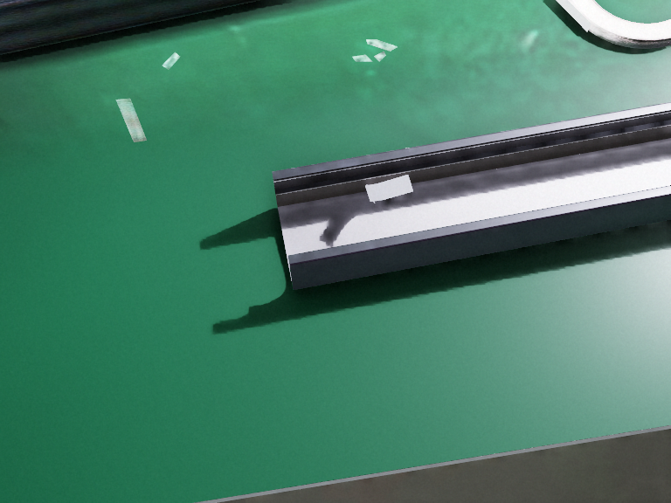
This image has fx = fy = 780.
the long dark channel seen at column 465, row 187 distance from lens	485 mm
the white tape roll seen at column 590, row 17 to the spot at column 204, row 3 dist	258 mm
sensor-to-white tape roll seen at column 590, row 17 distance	525 mm
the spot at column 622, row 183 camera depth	489 mm
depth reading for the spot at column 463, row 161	468 mm
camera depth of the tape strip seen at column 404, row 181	439 mm
